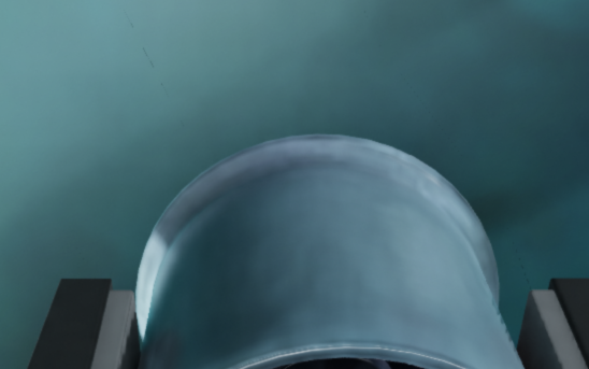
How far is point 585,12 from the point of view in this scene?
177 millimetres

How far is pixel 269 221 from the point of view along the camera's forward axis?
115mm

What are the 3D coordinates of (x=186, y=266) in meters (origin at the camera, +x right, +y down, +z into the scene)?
(-0.015, 0.011, 0.118)

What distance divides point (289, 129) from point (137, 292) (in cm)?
5.7

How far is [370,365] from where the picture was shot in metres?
0.115

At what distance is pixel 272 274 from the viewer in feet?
0.333

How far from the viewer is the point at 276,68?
0.584 feet

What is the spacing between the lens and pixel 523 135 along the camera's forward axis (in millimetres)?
186

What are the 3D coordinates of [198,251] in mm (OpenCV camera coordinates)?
(-13, 9, 119)

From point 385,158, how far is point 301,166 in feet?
0.043

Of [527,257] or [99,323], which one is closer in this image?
[99,323]

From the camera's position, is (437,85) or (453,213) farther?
(437,85)

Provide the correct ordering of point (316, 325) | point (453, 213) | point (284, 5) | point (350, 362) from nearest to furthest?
1. point (316, 325)
2. point (350, 362)
3. point (453, 213)
4. point (284, 5)

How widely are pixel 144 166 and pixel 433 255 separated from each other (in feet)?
0.292

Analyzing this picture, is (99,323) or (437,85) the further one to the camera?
(437,85)

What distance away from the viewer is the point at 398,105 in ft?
0.598

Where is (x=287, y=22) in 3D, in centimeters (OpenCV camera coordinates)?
(-0.1, -3.3, 17.5)

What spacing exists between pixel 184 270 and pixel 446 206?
43 millimetres

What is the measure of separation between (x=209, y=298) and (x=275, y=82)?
0.273 ft

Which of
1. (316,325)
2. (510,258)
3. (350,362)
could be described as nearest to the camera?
(316,325)

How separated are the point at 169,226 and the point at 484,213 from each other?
8.4 centimetres

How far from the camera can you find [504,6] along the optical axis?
176mm

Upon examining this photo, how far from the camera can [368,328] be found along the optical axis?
8.9 centimetres
